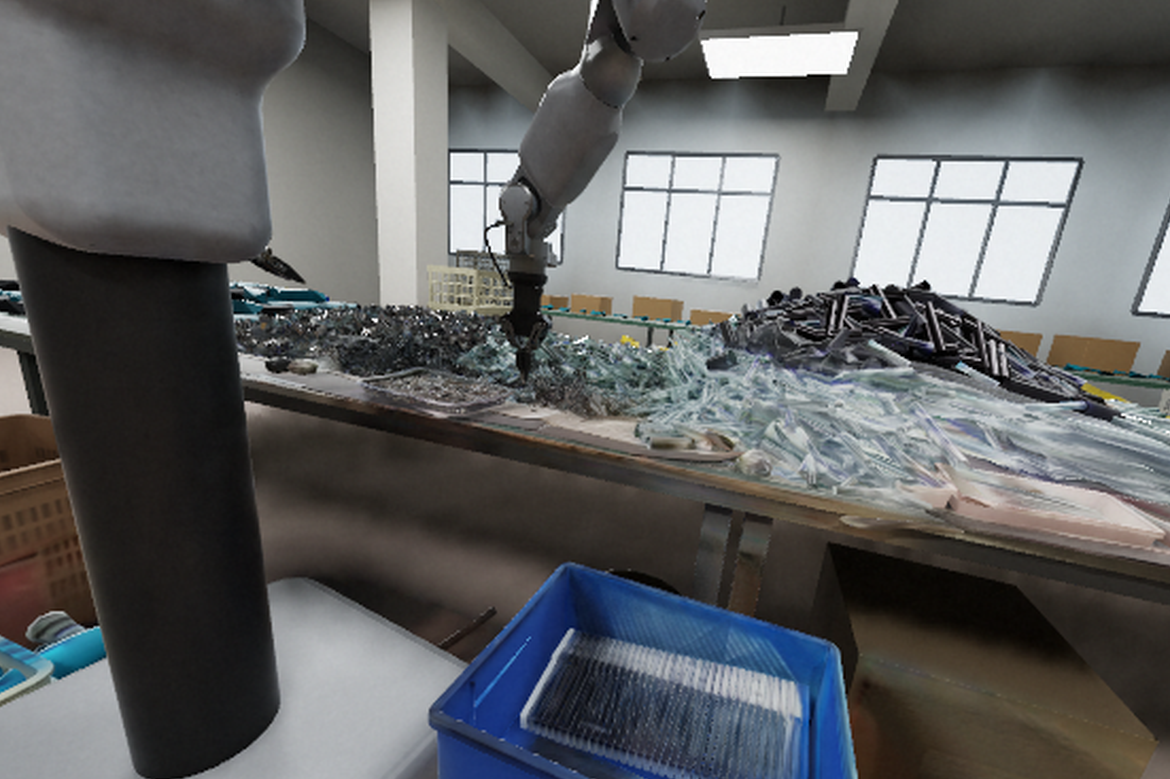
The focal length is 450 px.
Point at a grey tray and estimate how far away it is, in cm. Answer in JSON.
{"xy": [510, 391], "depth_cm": 90.3}
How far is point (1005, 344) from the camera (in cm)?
100.2
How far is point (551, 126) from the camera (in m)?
0.612
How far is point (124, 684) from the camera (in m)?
0.448
